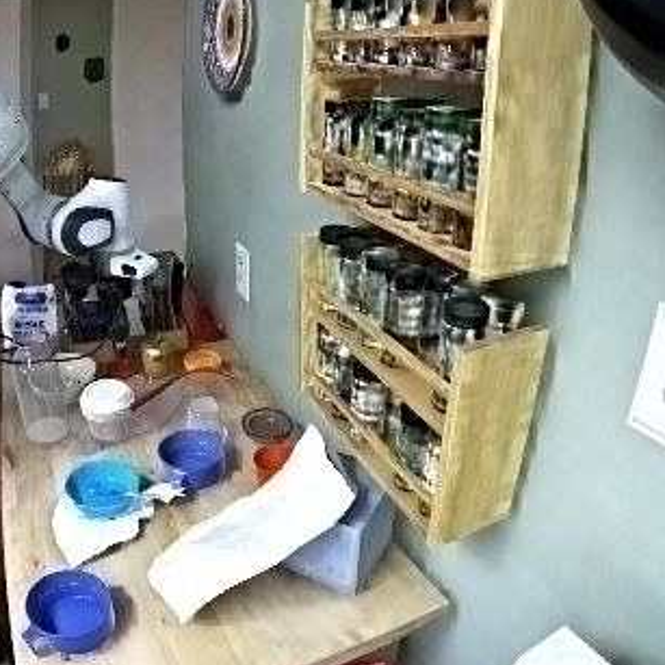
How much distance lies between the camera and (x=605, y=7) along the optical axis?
0.213 metres

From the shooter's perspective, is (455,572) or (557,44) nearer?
(557,44)

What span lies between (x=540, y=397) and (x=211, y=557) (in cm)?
40.7

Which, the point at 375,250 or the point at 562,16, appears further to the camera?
the point at 375,250

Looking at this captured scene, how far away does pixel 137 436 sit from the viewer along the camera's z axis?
1000 mm

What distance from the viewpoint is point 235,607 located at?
2.269 ft

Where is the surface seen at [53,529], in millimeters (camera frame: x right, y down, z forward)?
(-406, 305, 770)

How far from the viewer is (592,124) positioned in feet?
1.376

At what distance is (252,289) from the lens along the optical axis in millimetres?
1172

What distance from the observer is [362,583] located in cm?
73.5

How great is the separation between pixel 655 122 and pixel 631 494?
314 mm

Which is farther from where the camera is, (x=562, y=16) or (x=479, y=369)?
(x=479, y=369)

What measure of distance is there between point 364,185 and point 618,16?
388 millimetres

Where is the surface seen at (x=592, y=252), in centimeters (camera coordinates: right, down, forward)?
(21.7, -6.1, 45.2)

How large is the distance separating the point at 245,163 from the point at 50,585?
0.816 m

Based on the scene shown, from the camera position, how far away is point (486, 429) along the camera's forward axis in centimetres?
50.2

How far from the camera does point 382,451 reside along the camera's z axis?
24.05 inches
